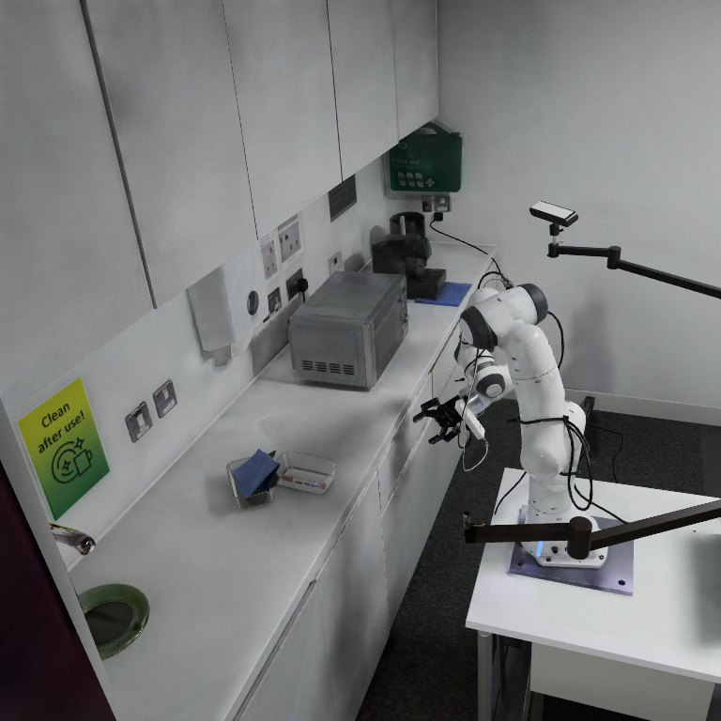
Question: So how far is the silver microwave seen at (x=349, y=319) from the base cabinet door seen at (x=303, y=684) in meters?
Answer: 1.09

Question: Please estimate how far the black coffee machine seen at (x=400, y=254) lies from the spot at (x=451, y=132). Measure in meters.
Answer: 0.76

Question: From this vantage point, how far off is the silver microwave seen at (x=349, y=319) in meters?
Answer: 2.22

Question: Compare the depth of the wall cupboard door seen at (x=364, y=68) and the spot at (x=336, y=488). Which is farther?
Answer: wall cupboard door seen at (x=364, y=68)

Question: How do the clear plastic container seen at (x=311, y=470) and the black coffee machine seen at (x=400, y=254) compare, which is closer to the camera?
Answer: clear plastic container

